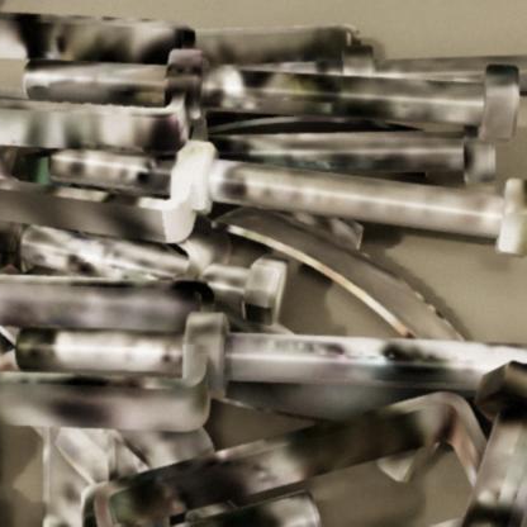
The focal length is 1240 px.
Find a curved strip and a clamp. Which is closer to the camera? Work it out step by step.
Curved strip: at (427, 323), depth ≈ 28.0 cm
Clamp: at (269, 457), depth ≈ 23.5 cm
Depths: 23.5 < 28.0
Closer to the camera: clamp
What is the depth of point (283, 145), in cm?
30.1
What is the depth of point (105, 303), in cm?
26.1
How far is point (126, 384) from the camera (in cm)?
23.8
